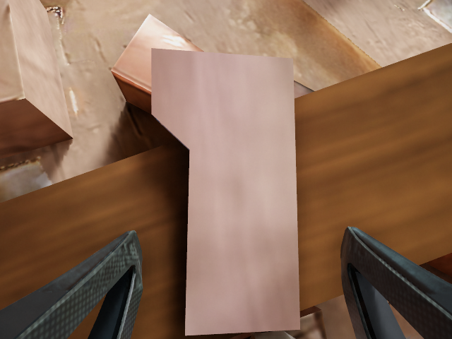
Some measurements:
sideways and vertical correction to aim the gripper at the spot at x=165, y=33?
left 0.045 metres, then up 0.063 metres

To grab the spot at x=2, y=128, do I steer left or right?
left

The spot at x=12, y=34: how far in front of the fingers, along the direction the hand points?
0.085 metres

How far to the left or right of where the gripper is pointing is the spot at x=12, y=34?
left 0.119 metres

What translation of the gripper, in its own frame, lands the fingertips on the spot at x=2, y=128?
left 0.130 metres, then up 0.019 metres, then forward 0.066 metres

